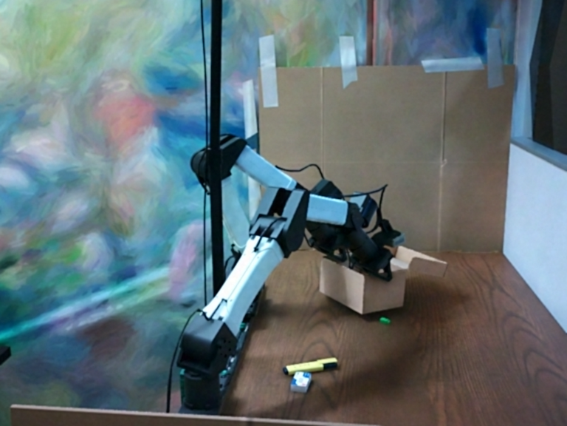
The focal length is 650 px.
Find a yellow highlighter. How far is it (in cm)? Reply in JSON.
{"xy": [289, 369], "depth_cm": 133.2}
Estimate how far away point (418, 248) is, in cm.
213.6
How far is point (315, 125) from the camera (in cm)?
207.4
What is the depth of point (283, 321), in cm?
160.5
